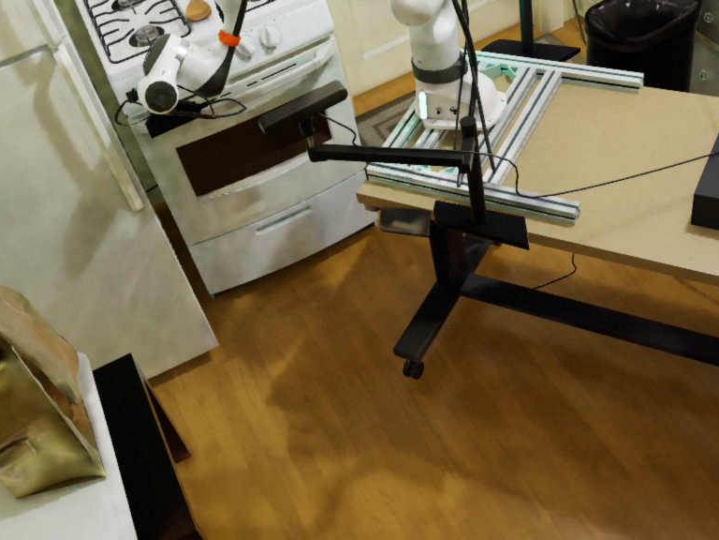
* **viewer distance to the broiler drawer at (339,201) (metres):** 2.82
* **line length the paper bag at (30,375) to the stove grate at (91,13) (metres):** 1.25
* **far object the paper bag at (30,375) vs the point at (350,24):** point at (350,24)
